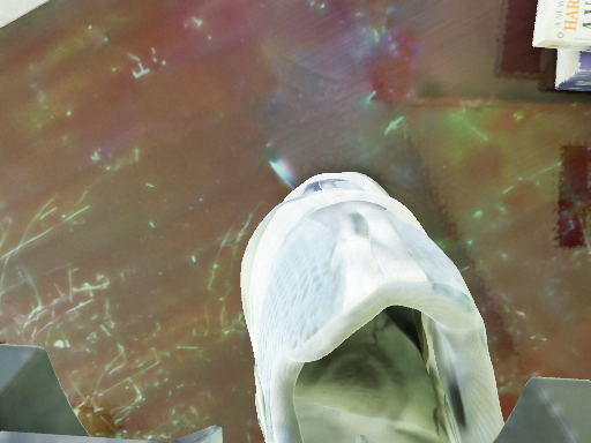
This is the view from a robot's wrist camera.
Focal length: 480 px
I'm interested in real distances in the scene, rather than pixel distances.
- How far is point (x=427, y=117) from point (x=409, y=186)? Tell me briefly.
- roughly 5.0 centimetres
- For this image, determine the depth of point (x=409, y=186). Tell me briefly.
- Roughly 34.2 centimetres from the viewpoint.
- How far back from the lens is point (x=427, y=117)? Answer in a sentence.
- It's 34.0 centimetres away.
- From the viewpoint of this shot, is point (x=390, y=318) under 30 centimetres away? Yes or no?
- Yes
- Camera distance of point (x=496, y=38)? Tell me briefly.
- 33.5 centimetres or so.
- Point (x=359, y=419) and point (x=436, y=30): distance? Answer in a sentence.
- It comes to 26.1 centimetres.
